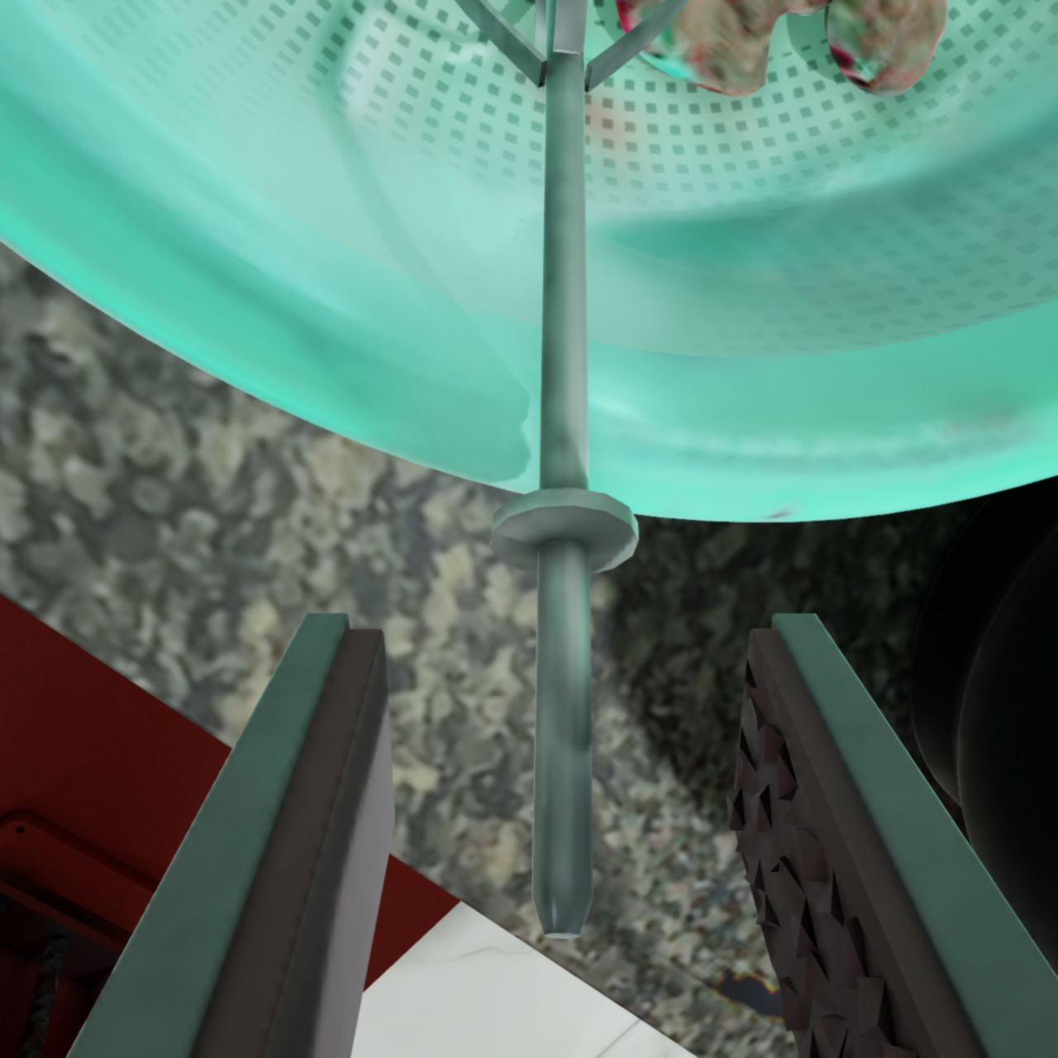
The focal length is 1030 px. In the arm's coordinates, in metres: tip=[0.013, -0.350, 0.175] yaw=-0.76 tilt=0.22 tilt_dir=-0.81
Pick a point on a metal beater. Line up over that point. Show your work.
Metal beater: pixel (536, 527)
Spot straight below the gripper: (389, 352)
Gap right in the image ≈ 0.002 m
Gap up in the image ≈ 0.010 m, after correcting for the viewing angle (in raw pixels, the point is below the landing spot)
Image right, in the arm's axes = (cos(yaw), sin(yaw)) = (cos(-0.76), sin(-0.76)) = (0.725, -0.689)
Image up, in the arm's axes = (-sin(yaw), cos(yaw)) = (0.689, 0.725)
Move = gap right * image right + gap up * image up = 0.002 * (0.725, -0.689) + 0.010 * (0.689, 0.725) = (0.008, 0.006) m
Goal = tip + move = (0.013, -0.350) + (0.008, 0.006) = (0.021, -0.344) m
Length of the move = sqrt(0.008^2 + 0.006^2) = 0.010 m
Already lined up (within 0.02 m)? 0.010 < 0.02, so yes
